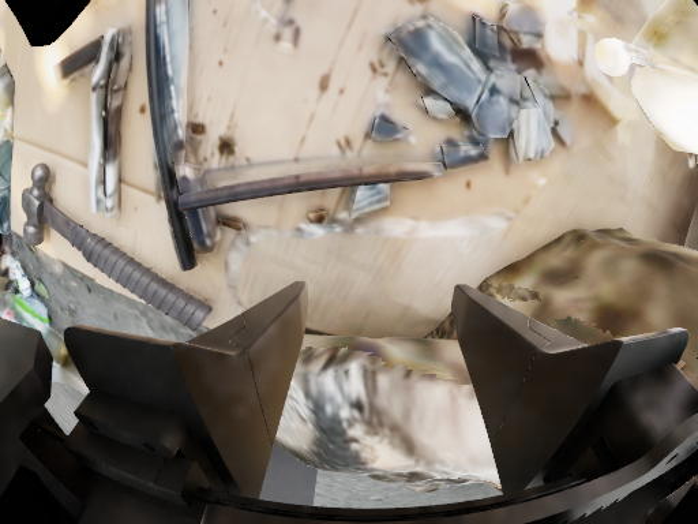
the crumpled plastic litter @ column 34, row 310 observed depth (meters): 0.393
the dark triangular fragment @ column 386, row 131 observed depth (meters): 0.236
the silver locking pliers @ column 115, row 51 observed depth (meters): 0.182
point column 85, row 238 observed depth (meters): 0.268
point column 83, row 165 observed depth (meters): 0.258
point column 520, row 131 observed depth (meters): 0.219
